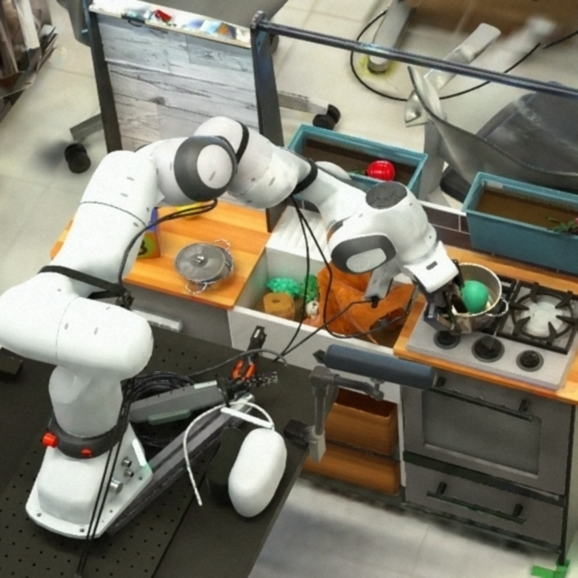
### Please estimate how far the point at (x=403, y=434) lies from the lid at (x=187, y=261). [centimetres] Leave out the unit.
55

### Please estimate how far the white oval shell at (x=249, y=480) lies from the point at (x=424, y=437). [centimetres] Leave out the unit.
72

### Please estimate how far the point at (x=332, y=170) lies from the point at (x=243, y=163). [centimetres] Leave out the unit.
49

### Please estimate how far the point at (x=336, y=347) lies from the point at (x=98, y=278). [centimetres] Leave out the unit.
38

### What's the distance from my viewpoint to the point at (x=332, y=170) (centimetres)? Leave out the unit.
348

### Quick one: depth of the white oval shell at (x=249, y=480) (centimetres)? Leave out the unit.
303

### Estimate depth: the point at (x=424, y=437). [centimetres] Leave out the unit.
367

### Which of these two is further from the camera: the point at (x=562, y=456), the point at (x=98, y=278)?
point at (x=562, y=456)

